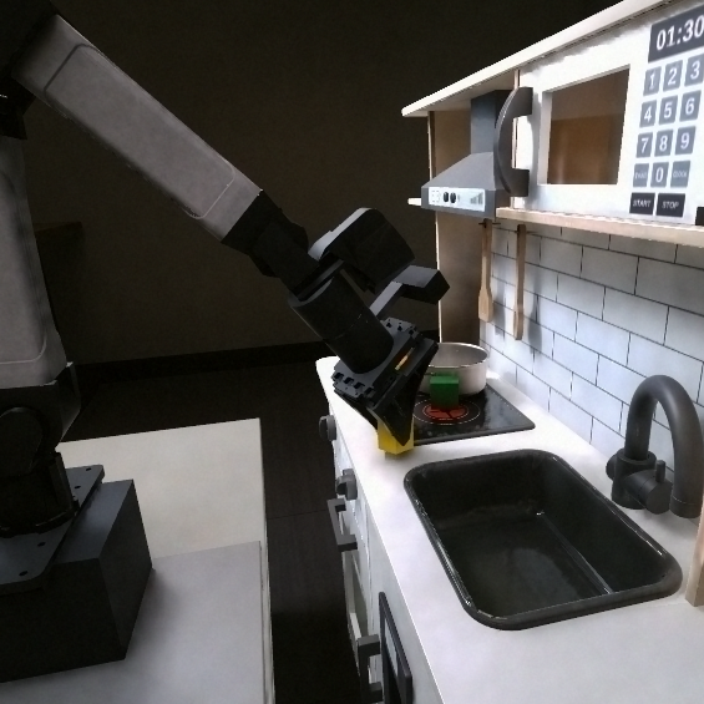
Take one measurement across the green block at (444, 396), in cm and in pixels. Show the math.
True span ≈ 4.4 cm
Endpoints: (444, 376), (444, 409)
Span in pixels = 409 - 376 = 33 px
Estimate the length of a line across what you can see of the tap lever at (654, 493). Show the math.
True span ≈ 5.0 cm
Endpoints: (651, 513), (661, 459)
Span in pixels = sqrt((661 - 651)^2 + (513 - 459)^2) = 55 px
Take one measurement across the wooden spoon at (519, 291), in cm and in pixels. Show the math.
True span ≈ 14.9 cm
Endpoints: (518, 339), (521, 224)
Span in pixels = sqrt((521 - 518)^2 + (339 - 224)^2) = 115 px
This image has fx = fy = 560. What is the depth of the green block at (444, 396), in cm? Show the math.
Depth = focal length * true span / span in pixels = 560 * 4.4 / 33 = 74.7 cm
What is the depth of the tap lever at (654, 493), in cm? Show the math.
Depth = focal length * true span / span in pixels = 560 * 5.0 / 55 = 50.9 cm
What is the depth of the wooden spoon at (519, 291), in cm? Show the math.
Depth = focal length * true span / span in pixels = 560 * 14.9 / 115 = 72.6 cm
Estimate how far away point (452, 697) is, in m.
0.339
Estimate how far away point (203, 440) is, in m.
0.983
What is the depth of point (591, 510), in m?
0.540
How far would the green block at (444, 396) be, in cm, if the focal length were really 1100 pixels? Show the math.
Depth = focal length * true span / span in pixels = 1100 * 4.4 / 33 = 146.7 cm
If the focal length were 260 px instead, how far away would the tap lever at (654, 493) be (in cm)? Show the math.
Depth = focal length * true span / span in pixels = 260 * 5.0 / 55 = 23.6 cm
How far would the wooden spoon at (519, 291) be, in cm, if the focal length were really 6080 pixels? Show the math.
Depth = focal length * true span / span in pixels = 6080 * 14.9 / 115 = 787.8 cm
